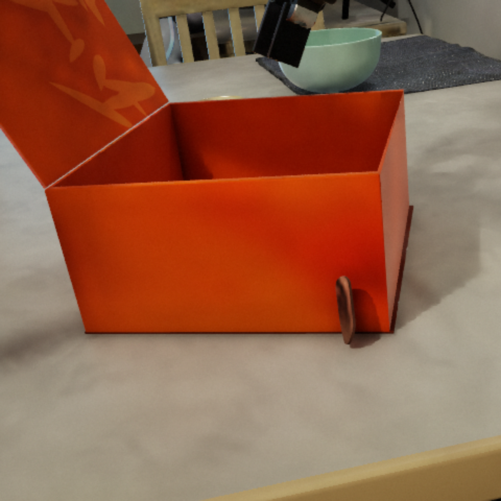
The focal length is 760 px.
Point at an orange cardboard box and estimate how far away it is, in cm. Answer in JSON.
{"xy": [133, 232], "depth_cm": 45.0}
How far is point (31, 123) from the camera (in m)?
0.458
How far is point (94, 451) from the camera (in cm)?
37.7
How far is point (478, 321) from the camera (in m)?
0.460
